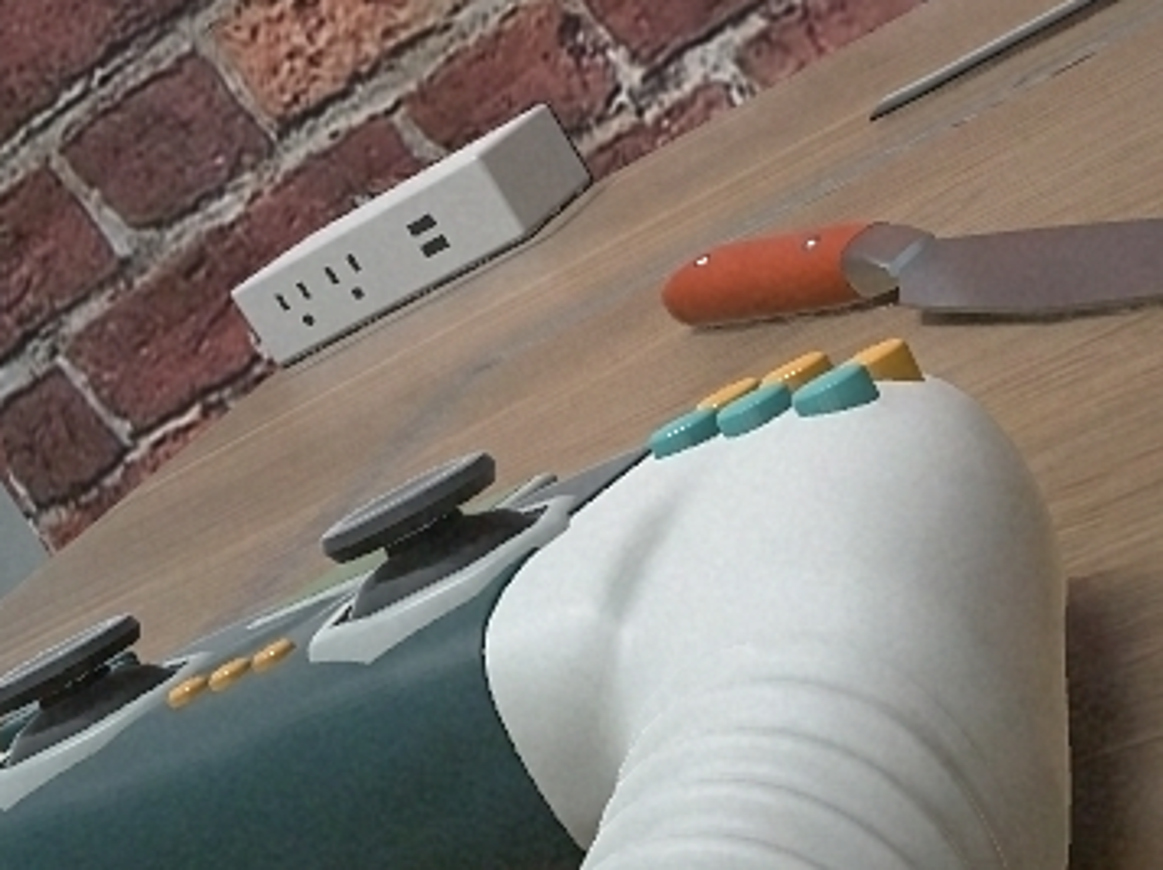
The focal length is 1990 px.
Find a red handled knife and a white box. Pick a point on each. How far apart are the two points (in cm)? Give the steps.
Red handled knife: at (904, 252), depth ≈ 36.2 cm
White box: at (382, 242), depth ≈ 81.0 cm
Difference in the image plane ≈ 18.2 cm
Depth difference = 81.0 - 36.2 = 44.8 cm
Distance = √(difference in the image plane² + depth difference²) = √(18.2² + 44.8²) = 48.4 cm
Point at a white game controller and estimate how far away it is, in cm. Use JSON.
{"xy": [633, 676], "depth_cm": 15.4}
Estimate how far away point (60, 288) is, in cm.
93.8
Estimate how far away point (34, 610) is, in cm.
61.9
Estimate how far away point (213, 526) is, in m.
0.575
